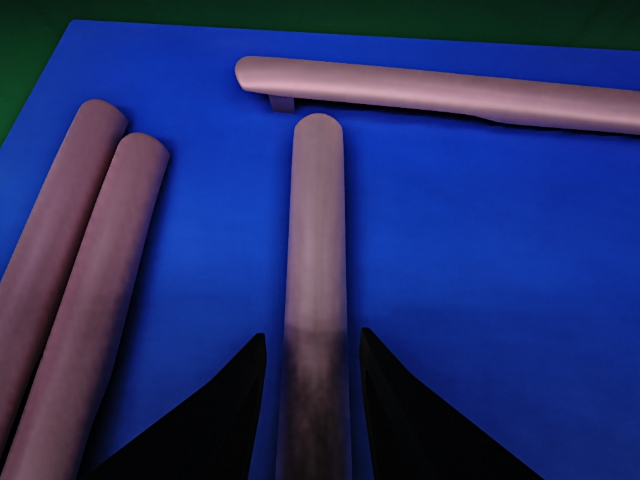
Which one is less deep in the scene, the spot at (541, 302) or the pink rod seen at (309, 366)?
Closer: the pink rod seen at (309, 366)
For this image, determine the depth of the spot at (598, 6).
20.6 cm from the camera.
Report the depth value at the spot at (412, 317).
It's 13.1 cm away.
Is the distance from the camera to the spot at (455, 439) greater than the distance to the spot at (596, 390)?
no
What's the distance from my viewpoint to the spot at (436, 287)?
It's about 13.6 cm away.
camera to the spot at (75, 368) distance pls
11.0 cm.
